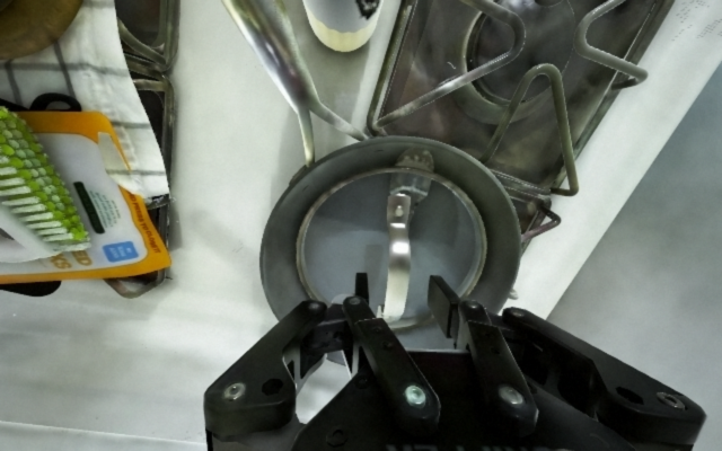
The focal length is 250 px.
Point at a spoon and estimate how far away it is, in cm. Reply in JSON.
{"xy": [419, 160], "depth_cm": 18.5}
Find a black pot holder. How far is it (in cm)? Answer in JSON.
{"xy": [37, 106], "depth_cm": 17.4}
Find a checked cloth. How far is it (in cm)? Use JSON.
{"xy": [88, 67], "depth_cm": 17.0}
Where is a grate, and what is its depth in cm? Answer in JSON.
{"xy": [617, 64], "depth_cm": 19.6}
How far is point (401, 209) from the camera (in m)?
0.186
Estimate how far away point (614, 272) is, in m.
0.291
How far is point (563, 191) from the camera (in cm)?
24.9
